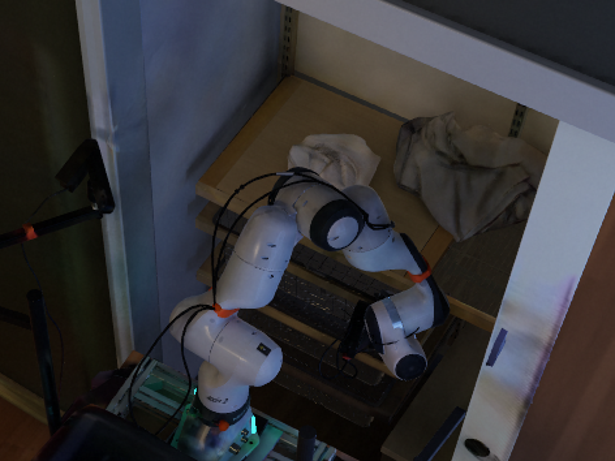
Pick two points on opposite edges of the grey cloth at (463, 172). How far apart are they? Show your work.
True size ≈ 26.2 cm
Edges: (441, 227), (483, 126)
Size in pixels = √((483 - 441)² + (227 - 126)²) = 109 px
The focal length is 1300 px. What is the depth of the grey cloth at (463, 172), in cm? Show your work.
Distance = focal length · true size / size in pixels = 1300 · 26.2 / 109 = 312.5 cm
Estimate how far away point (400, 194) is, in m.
3.102
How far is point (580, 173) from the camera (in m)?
2.028
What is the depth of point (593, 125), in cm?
187.4
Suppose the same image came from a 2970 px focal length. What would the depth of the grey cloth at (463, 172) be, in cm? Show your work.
Distance = focal length · true size / size in pixels = 2970 · 26.2 / 109 = 713.9 cm
